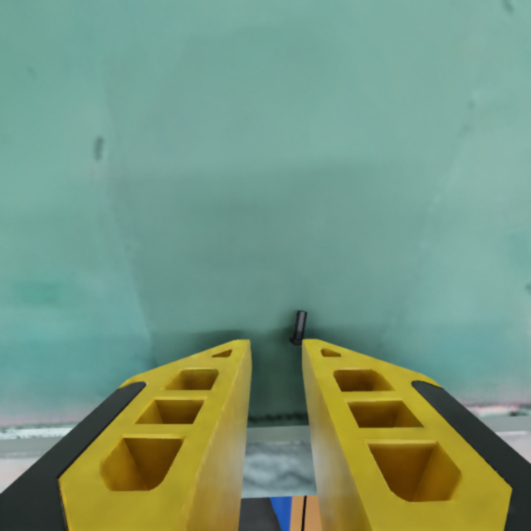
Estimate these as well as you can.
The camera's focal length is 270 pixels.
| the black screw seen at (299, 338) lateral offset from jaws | 0.9cm to the right |
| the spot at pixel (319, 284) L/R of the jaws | right |
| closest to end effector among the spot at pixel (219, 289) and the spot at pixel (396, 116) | the spot at pixel (219, 289) |
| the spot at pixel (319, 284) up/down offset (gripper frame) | 1.5cm up |
